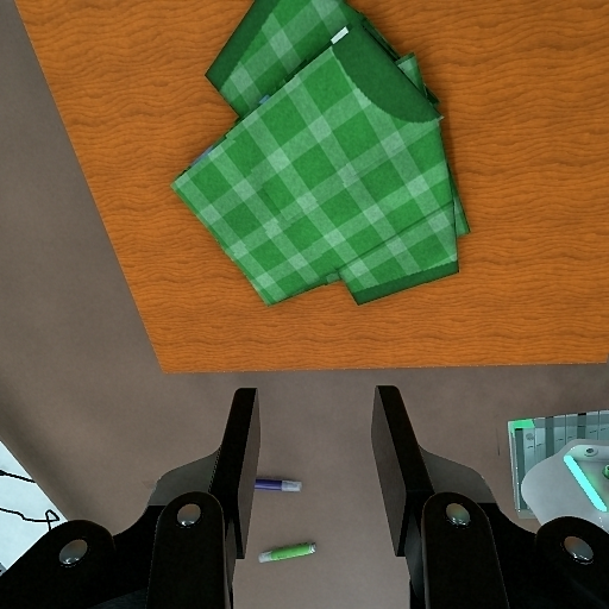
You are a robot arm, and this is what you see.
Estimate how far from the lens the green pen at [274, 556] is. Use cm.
Somewhere near 79.7 cm.
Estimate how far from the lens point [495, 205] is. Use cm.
Somewhere near 32.9 cm.
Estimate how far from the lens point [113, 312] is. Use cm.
Somewhere near 58.6 cm.
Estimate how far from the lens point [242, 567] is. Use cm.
Somewhere near 86.6 cm.
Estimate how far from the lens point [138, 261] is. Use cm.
Somewhere near 41.8 cm.
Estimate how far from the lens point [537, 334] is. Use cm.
Somewhere near 37.7 cm.
